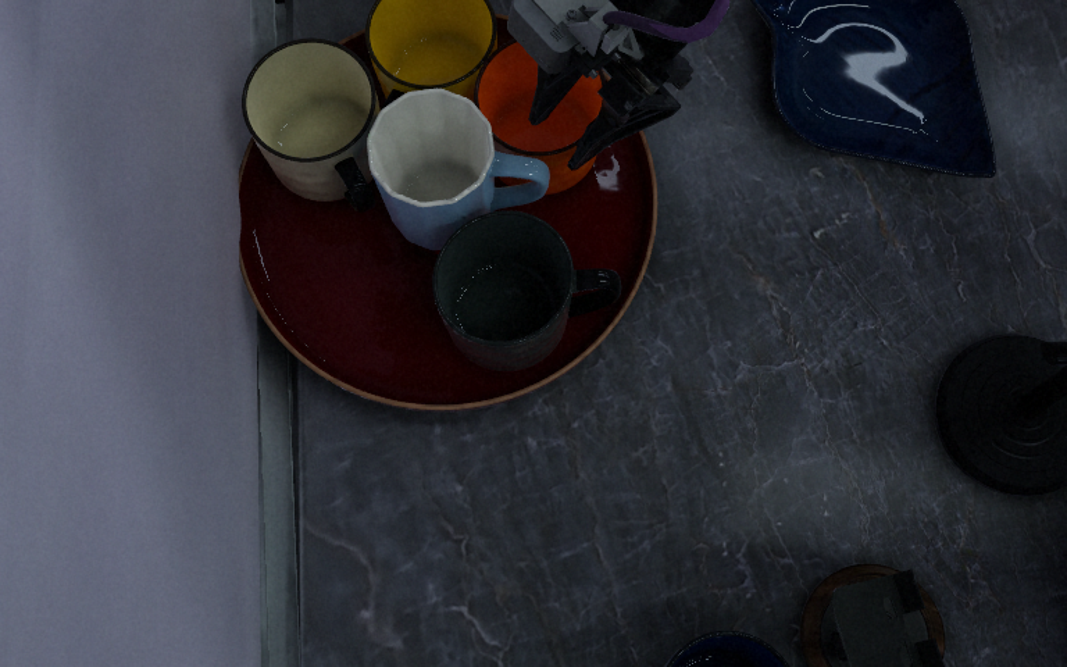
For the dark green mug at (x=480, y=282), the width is 0.096 m.
